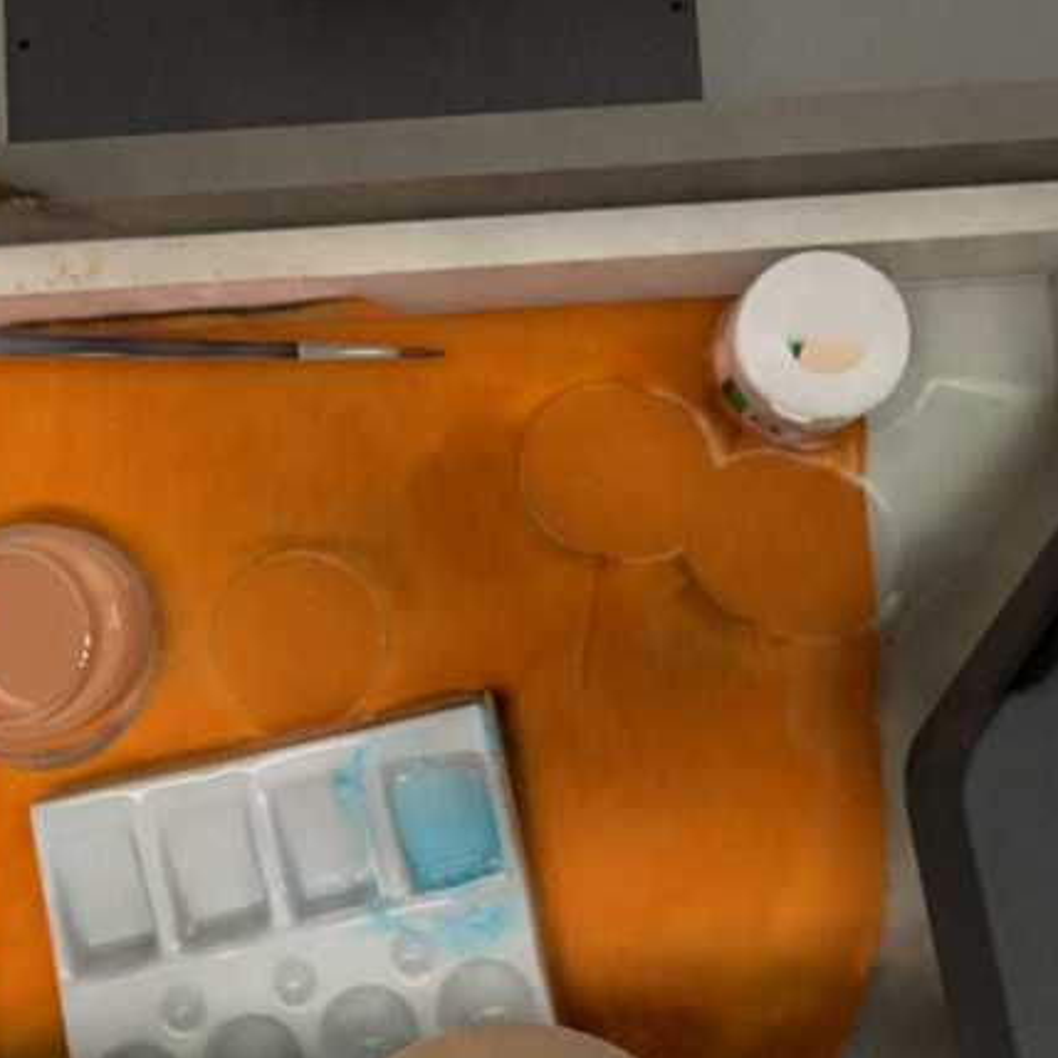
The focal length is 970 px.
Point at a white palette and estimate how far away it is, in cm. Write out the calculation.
Pixel: (391, 933)
Edges: (59, 989), (528, 880)
Apparent size = sqrt((528 - 59)^2 + (989 - 880)^2) = 481 px
Physical size ≈ 16.6 cm
Distance = focal length * physical size / apparent size = 970 * 16.6 / 481 = 33.5 cm
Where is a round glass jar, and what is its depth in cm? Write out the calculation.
Pixel: (60, 643)
Edges: (28, 524), (28, 743)
Apparent size = 743 - 524 = 219 px
Physical size ≈ 7.5 cm
Distance = focal length * physical size / apparent size = 970 * 7.5 / 219 = 33.2 cm
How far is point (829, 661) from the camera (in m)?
0.36
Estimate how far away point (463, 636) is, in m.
0.36
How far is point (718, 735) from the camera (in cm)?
36.1
